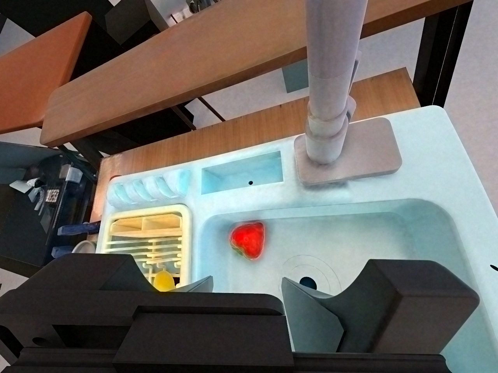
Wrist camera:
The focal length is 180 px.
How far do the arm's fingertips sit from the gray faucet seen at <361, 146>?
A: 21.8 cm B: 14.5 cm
B
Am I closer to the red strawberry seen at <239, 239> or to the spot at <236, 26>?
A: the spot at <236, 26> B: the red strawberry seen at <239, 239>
B
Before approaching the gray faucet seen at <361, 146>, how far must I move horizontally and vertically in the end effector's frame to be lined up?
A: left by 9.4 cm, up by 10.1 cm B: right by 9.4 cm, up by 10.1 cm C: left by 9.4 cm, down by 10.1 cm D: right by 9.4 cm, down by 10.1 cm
B
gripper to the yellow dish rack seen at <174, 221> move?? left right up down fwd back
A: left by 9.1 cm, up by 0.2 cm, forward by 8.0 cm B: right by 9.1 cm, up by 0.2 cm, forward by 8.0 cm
A
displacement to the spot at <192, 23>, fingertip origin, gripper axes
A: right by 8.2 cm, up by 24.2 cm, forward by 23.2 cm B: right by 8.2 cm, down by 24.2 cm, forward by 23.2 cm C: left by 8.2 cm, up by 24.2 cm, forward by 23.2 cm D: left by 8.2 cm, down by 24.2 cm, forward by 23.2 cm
C
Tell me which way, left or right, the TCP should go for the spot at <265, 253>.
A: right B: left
A
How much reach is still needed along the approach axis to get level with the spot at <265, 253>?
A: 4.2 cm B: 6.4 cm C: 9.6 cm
B
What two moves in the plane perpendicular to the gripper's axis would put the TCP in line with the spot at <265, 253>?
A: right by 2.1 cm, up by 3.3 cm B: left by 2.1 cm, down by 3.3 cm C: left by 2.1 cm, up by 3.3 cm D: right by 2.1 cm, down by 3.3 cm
D
